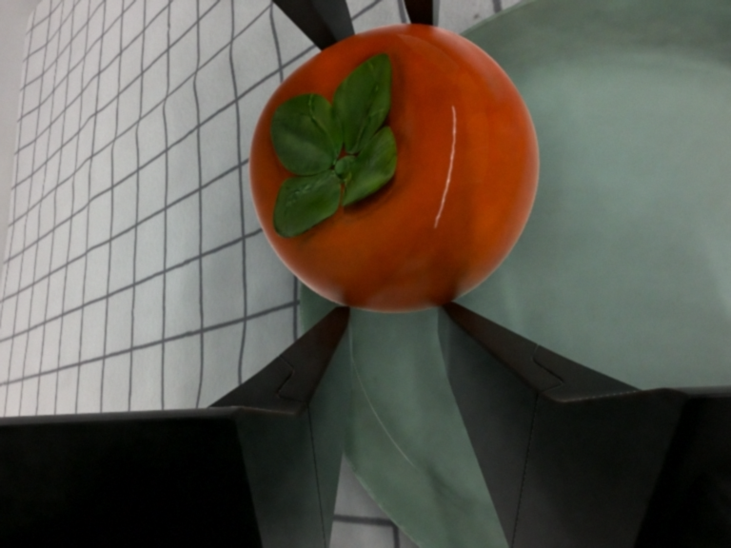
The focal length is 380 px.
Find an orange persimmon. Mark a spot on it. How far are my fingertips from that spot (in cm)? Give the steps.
Where the fingertips would meet: at (393, 321), depth ~ 10.9 cm
Orange persimmon: at (383, 160), depth ~ 8.6 cm
Ahead = object depth - fingertip depth = 8.6 - 10.9 = -2.3 cm
Right of the fingertips ~ -0.4 cm
Down from the fingertips ~ -3.9 cm
Total distance = sqrt(ahead**2 + right**2 + down**2) = sqrt((-2.3)**2 + (-0.4)**2 + (-3.9)**2) = 4.5 cm
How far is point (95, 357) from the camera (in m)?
0.29
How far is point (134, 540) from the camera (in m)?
0.04
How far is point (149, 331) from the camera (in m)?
0.26
